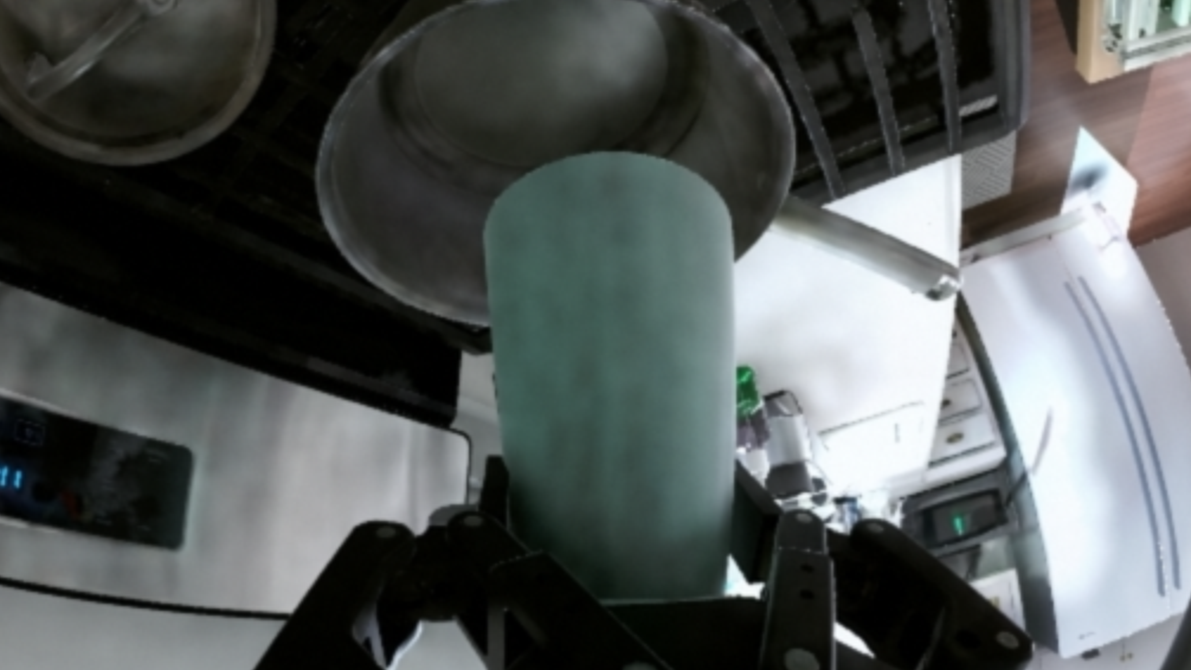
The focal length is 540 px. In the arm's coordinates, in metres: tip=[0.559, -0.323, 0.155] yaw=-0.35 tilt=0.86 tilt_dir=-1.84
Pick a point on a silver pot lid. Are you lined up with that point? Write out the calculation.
Silver pot lid: at (91, 24)
Where the gripper would land if it went straight down: (551, 85)
Error right in the picture ~ -0.219 m
Error up in the picture ~ 0.090 m
Picture right, in the arm's axes = (cos(yaw), sin(yaw)) = (cos(-0.35), sin(-0.35)) = (0.939, -0.343)
Picture up, in the arm's axes = (-sin(yaw), cos(yaw)) = (0.343, 0.939)
Move = error right * picture right + error up * picture up = -0.219 * (0.939, -0.343) + 0.090 * (0.343, 0.939) = (-0.175, 0.160) m
Target = tip + move = (0.559, -0.323) + (-0.175, 0.160) = (0.384, -0.163) m
Length of the move = sqrt((-0.175)**2 + 0.160**2) = 0.237 m
Lined up (within 0.02 m)? 0.237 >= 0.02, so no
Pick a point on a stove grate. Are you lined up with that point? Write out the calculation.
Stove grate: at (1016, 62)
Where the gripper would land if it went straight down: (551, 85)
Error right in the picture ~ 0.293 m
Error up in the picture ~ 0.080 m
Picture right, in the arm's axes = (cos(yaw), sin(yaw)) = (cos(-0.35), sin(-0.35)) = (0.939, -0.343)
Picture up, in the arm's axes = (-sin(yaw), cos(yaw)) = (0.343, 0.939)
Move = error right * picture right + error up * picture up = 0.293 * (0.939, -0.343) + 0.080 * (0.343, 0.939) = (0.303, -0.025) m
Target = tip + move = (0.559, -0.323) + (0.303, -0.025) = (0.862, -0.348) m
Length of the move = sqrt(0.303**2 + (-0.025)**2) = 0.304 m
Lined up (within 0.02 m)? 0.304 >= 0.02, so no
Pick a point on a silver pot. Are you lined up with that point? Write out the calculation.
Silver pot: at (417, 200)
Where the gripper would land if it went straight down: (551, 85)
Error right in the picture ~ -0.072 m
Error up in the picture ~ -0.049 m
Picture right, in the arm's axes = (cos(yaw), sin(yaw)) = (cos(-0.35), sin(-0.35)) = (0.939, -0.343)
Picture up, in the arm's axes = (-sin(yaw), cos(yaw)) = (0.343, 0.939)
Move = error right * picture right + error up * picture up = -0.072 * (0.939, -0.343) + (-0.049) * (0.343, 0.939) = (-0.084, -0.021) m
Target = tip + move = (0.559, -0.323) + (-0.084, -0.021) = (0.475, -0.344) m
Length of the move = sqrt((-0.084)**2 + (-0.021)**2) = 0.087 m
Lined up (within 0.02 m)? 0.087 >= 0.02, so no
